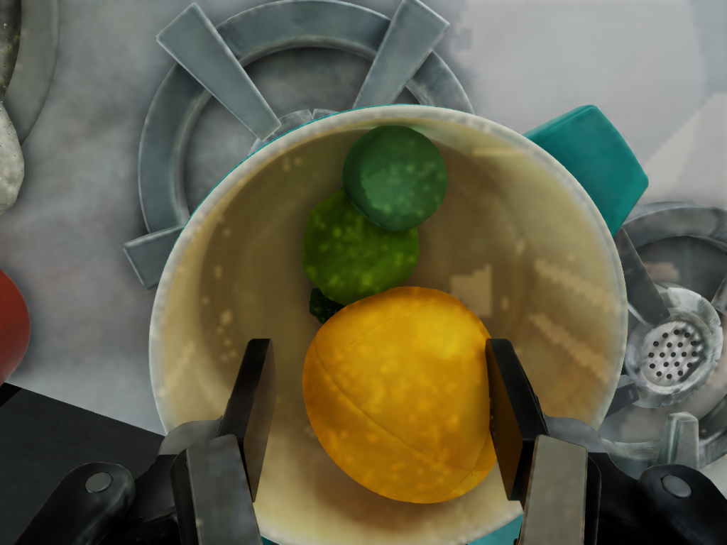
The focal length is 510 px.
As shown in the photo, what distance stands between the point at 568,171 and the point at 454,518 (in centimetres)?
10.5

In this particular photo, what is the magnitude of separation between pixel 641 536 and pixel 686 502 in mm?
11

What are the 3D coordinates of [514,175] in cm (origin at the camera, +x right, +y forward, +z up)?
(4.4, 15.1, 2.9)

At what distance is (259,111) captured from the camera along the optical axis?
6.71 inches

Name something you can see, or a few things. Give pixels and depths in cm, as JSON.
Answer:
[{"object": "yellow-orange toy", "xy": [431, 398], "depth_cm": 13.2}, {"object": "dark green ball", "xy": [387, 172], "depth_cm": 13.4}]

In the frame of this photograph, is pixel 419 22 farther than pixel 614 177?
Yes

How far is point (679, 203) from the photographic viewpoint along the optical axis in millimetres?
218

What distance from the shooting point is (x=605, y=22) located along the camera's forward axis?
8.01 inches

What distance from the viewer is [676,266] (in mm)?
231

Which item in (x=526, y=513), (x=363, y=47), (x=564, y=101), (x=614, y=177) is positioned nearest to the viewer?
(x=526, y=513)

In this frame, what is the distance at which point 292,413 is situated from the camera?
19.1 cm

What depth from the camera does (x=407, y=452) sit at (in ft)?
0.435

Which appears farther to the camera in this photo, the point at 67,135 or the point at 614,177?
the point at 67,135

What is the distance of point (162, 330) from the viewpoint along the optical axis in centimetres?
12.3

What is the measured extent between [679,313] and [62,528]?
0.758ft

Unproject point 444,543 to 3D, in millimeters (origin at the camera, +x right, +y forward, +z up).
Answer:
(23, 147, -78)

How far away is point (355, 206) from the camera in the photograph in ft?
0.491

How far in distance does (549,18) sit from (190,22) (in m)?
0.134
